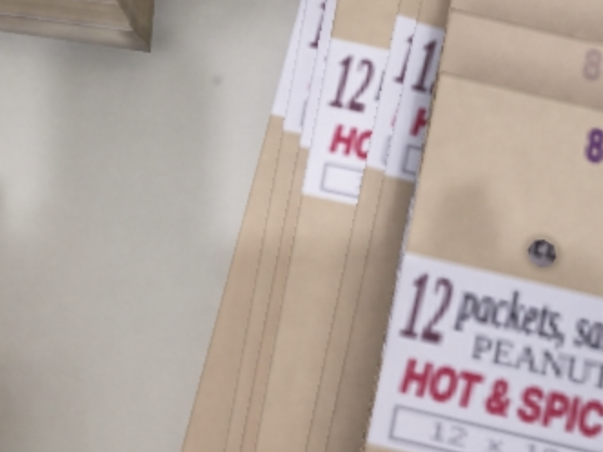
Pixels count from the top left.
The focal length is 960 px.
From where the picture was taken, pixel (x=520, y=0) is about 0.177m away.
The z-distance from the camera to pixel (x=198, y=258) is 0.170m.
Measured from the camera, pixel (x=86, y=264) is 0.167m away.
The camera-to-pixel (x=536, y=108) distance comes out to 0.165m.
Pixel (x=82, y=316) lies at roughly 0.165m from the camera.
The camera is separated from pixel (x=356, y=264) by 0.169m.
